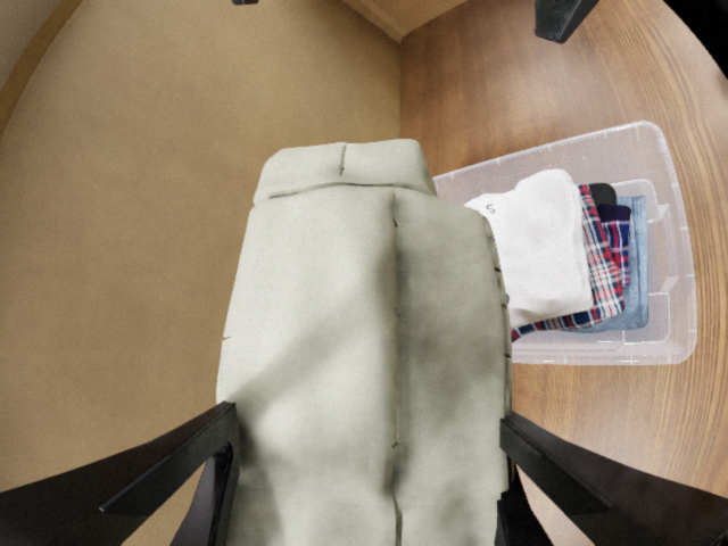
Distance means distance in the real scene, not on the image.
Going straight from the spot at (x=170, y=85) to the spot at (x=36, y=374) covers 45.1 cm.
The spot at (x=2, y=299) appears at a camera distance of 22.2 cm.
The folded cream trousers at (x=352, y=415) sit 7.6 cm from the camera.
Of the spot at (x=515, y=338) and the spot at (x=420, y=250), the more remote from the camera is the spot at (x=515, y=338).
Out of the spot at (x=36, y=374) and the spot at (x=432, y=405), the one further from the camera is the spot at (x=36, y=374).
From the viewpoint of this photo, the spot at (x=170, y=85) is 38.9 cm away.
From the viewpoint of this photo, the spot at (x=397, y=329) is 8.7 cm away.
